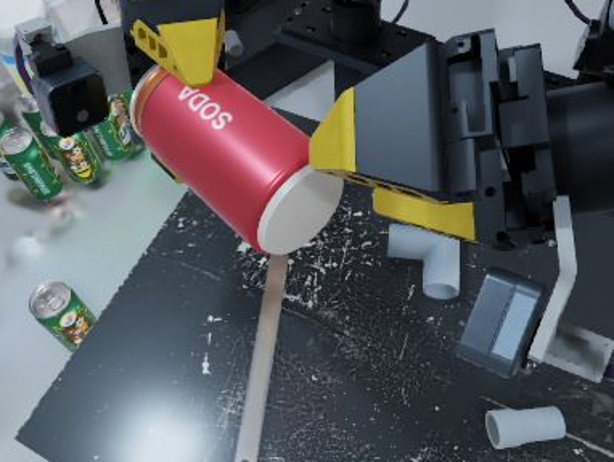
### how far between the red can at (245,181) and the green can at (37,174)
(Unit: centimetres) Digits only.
70.4

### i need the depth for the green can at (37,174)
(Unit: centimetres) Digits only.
89.0

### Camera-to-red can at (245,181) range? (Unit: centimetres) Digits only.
30.5

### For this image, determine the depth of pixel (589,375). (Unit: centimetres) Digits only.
26.6

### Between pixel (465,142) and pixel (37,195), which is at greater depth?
pixel (37,195)

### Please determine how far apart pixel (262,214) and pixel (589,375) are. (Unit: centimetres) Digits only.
16.7

